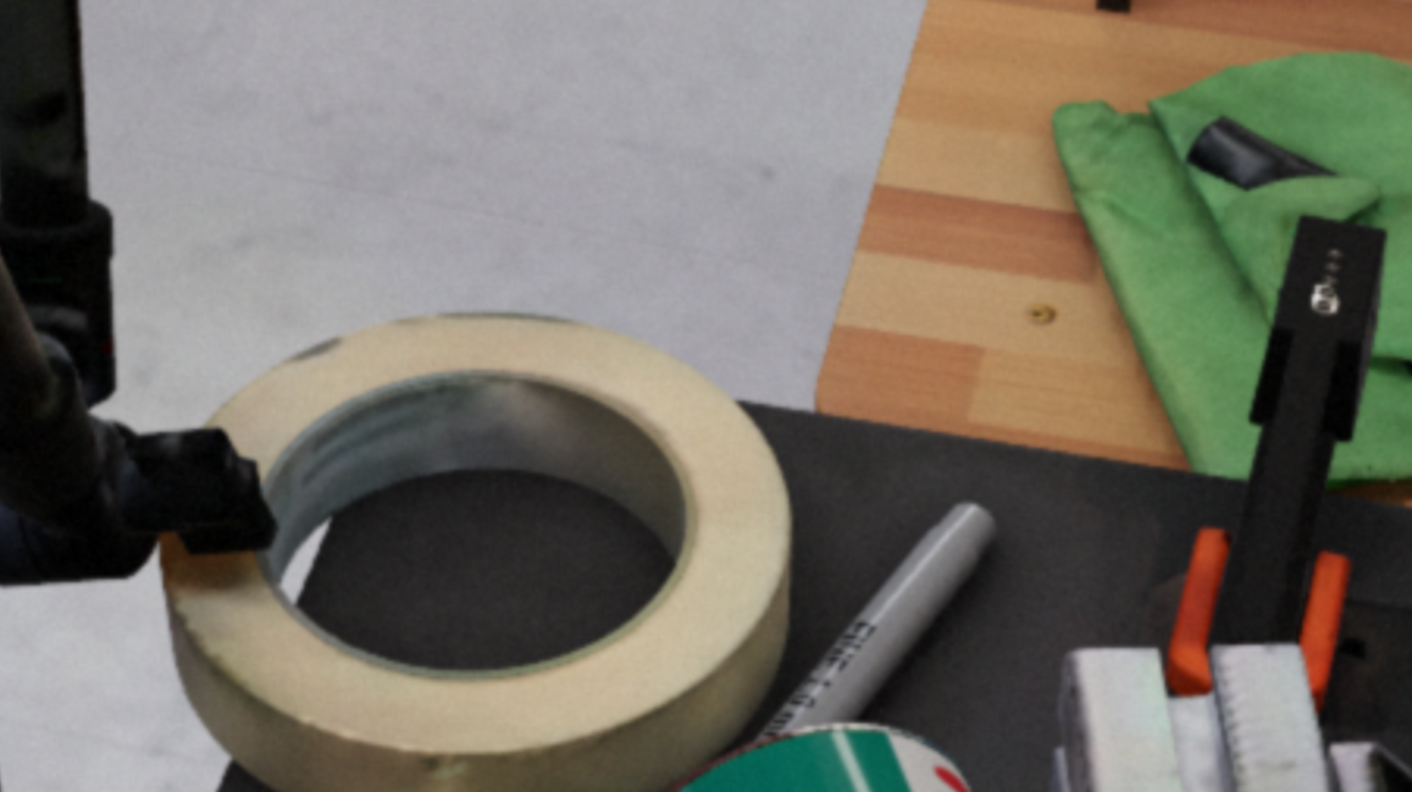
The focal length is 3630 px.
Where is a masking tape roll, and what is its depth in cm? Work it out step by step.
Position in the image: (449, 784)
Edge pixels: (163, 577), (788, 577)
Apparent span = 788 - 163 = 625 px
True span ≈ 11.2 cm
Depth = focal length · true span / apparent span = 3630 · 11.2 / 625 = 65.0 cm
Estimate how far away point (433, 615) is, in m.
0.675
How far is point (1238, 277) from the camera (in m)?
0.970
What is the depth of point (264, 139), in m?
1.930
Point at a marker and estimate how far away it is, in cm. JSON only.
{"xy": [840, 668], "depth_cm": 65.1}
